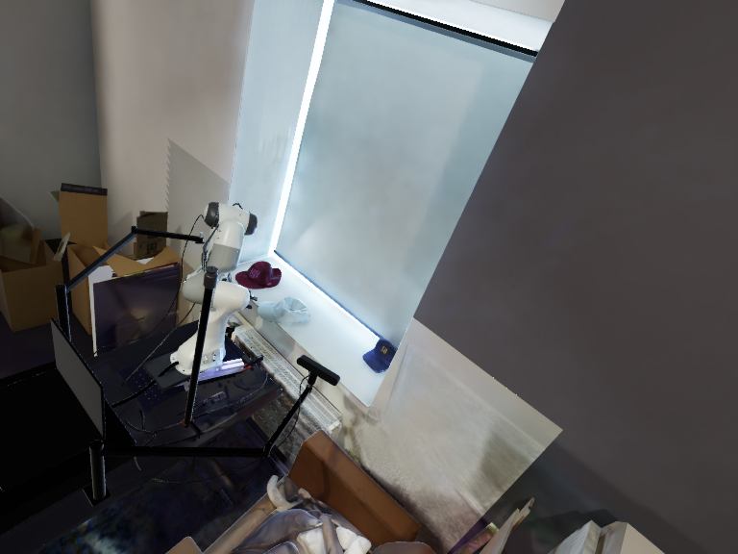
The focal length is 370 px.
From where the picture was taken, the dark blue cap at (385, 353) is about 2.00 m away.
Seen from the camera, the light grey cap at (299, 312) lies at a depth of 2.05 m.
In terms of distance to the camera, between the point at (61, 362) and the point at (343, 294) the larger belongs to the point at (343, 294).
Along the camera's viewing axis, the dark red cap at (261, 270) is 2.28 m out.
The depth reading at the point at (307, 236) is 2.32 m.
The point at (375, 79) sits 1.82 m from the camera.
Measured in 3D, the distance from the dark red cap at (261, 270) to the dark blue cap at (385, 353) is 0.91 m.
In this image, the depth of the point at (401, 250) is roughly 1.92 m.
